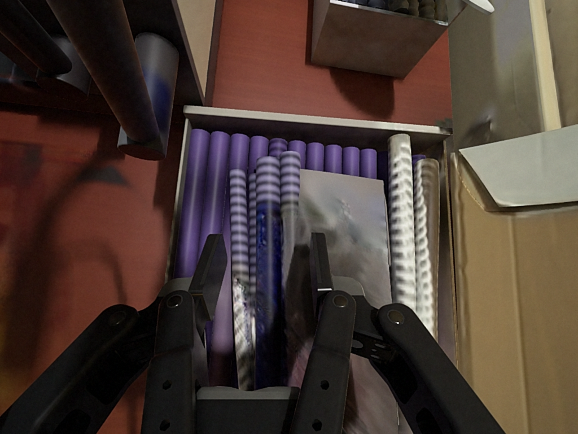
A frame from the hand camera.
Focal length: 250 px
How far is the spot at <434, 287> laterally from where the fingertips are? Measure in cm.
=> right 10.9 centimetres
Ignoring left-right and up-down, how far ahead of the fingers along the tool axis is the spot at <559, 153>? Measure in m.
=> 0.042 metres
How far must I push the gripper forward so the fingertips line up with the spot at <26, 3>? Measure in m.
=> 0.043 metres
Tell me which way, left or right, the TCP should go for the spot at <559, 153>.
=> right
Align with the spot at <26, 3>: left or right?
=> left
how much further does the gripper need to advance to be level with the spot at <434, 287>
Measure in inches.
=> 0.2 inches
